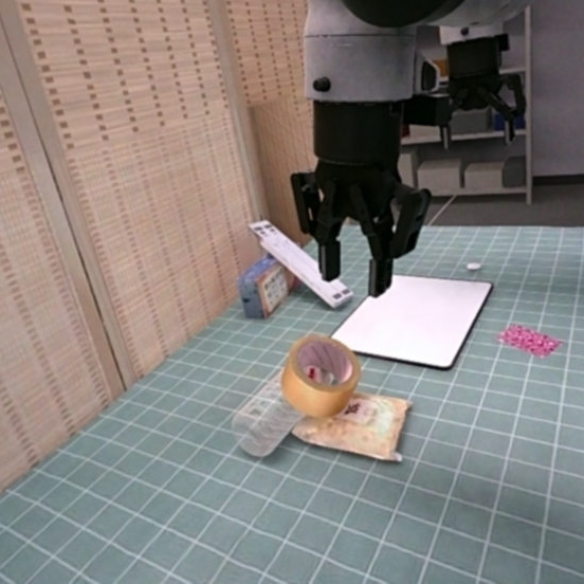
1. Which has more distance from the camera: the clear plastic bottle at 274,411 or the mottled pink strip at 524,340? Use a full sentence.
Between the mottled pink strip at 524,340 and the clear plastic bottle at 274,411, the more distant from the lens is the mottled pink strip.
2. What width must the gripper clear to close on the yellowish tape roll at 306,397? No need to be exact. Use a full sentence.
The real width of the yellowish tape roll at 306,397 is roughly 9 centimeters.
